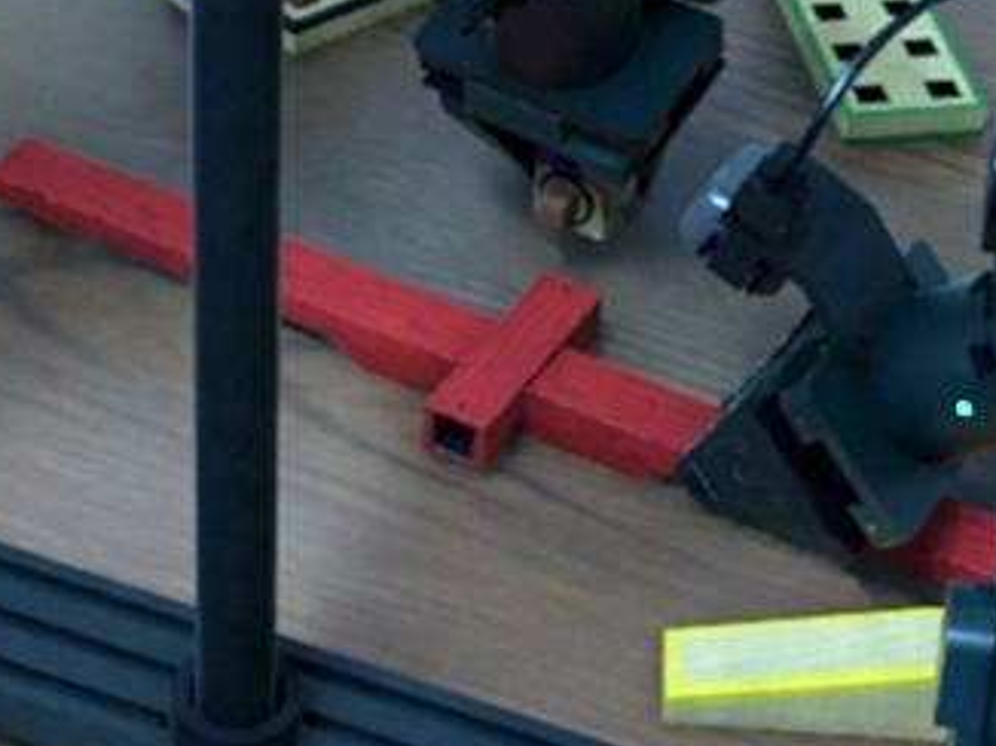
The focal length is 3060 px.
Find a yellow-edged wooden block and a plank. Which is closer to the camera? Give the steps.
Yellow-edged wooden block: pixel (838, 664), depth: about 101.6 cm
Plank: pixel (551, 319), depth: about 115.7 cm
Depths: 101.6 < 115.7
Closer: yellow-edged wooden block
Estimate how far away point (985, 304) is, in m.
1.003
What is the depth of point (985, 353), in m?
1.009
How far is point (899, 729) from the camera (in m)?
1.020
